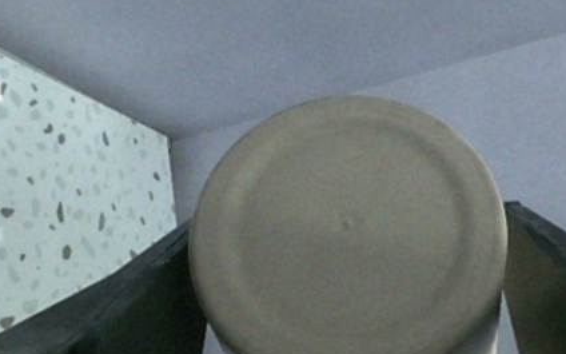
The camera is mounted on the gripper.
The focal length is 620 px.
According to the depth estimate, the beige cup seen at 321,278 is 11.5 centimeters from the camera.
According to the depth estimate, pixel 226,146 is 107.1 centimeters from the camera.
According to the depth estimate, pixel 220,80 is 91.0 centimeters from the camera.
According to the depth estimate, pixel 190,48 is 81.2 centimeters from the camera.
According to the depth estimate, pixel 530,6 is 81.3 centimeters from the camera.
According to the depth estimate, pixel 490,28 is 86.3 centimeters from the camera.
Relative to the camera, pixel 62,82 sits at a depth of 84.3 centimeters.
